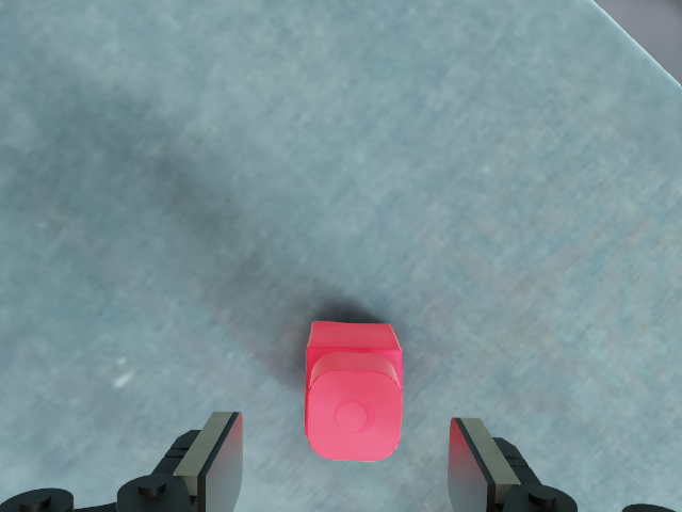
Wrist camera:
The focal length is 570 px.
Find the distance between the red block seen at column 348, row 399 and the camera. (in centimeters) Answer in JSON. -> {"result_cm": 17}
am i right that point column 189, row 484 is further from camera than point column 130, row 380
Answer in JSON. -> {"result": false}
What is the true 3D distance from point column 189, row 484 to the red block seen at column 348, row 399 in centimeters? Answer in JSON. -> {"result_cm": 7}
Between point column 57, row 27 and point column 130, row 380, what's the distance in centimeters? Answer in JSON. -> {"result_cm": 14}
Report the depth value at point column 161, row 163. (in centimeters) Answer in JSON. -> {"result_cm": 22}
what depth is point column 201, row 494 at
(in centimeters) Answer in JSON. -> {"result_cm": 11}
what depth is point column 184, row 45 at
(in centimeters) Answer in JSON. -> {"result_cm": 22}
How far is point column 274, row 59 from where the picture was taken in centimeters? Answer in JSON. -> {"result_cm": 22}
